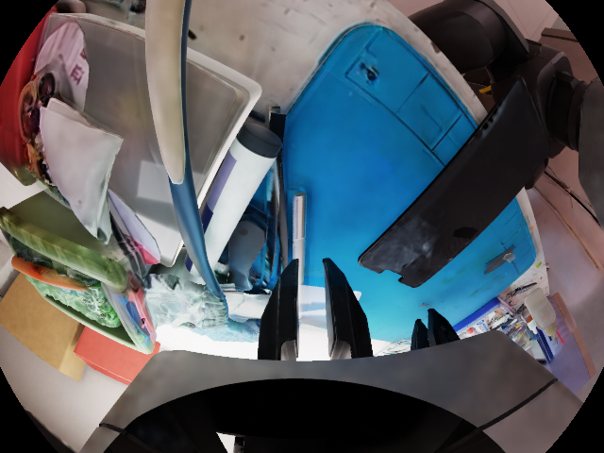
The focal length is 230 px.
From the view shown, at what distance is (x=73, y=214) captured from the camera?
8.0cm

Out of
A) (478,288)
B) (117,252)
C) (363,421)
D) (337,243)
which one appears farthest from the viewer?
(478,288)

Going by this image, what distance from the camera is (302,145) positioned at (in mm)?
97

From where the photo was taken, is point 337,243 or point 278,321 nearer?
point 278,321

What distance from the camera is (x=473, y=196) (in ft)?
0.365

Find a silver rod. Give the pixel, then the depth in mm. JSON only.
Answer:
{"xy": [301, 243], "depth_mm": 127}

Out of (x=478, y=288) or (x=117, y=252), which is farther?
(x=478, y=288)

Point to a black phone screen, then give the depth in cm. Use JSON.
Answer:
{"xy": [463, 198], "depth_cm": 11.2}

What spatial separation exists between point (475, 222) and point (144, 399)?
171 millimetres

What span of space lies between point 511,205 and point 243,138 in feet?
0.586

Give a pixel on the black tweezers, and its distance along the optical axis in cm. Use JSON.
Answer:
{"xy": [273, 217], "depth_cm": 11.6}

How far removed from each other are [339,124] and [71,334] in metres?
0.407

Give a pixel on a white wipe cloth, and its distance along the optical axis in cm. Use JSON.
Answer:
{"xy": [92, 154], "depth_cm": 5.9}

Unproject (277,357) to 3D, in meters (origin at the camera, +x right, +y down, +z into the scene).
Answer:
(-0.008, 0.045, 0.071)

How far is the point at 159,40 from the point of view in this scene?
0.123ft

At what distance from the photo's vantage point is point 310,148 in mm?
98

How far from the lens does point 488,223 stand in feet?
0.408

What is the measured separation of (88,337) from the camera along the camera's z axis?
0.187m

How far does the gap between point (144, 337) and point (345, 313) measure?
0.119 m

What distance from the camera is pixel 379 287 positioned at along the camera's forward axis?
165mm

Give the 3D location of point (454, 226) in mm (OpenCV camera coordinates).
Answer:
(98, 0, 126)

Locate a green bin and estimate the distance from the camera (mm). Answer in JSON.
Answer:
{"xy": [85, 260], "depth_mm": 63}
